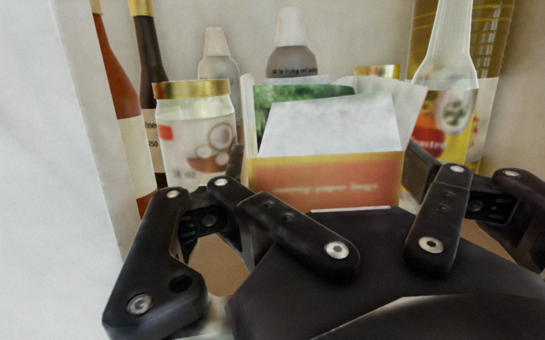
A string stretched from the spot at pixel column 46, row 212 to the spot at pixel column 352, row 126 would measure 122 millimeters.
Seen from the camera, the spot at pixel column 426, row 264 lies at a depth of 70 millimeters.
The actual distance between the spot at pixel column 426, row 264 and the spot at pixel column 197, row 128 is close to 224 millimeters.
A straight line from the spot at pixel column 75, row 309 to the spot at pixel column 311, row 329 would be 108 millimeters long.
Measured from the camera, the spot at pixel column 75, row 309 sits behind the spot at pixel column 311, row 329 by 54 millimeters.
